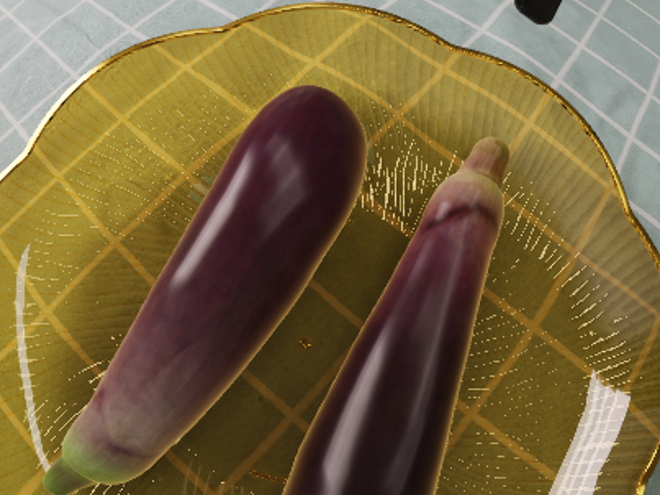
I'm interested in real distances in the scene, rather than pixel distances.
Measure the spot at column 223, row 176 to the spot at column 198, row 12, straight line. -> 141 mm.
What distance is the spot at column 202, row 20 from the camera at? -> 224 mm.
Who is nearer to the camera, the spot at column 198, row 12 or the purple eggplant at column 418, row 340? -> The purple eggplant at column 418, row 340.
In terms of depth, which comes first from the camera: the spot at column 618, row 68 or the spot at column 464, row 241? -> The spot at column 464, row 241.
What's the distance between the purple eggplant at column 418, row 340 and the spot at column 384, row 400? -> 19 mm.
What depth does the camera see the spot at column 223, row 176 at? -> 138 mm.
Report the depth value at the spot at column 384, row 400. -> 122 mm.
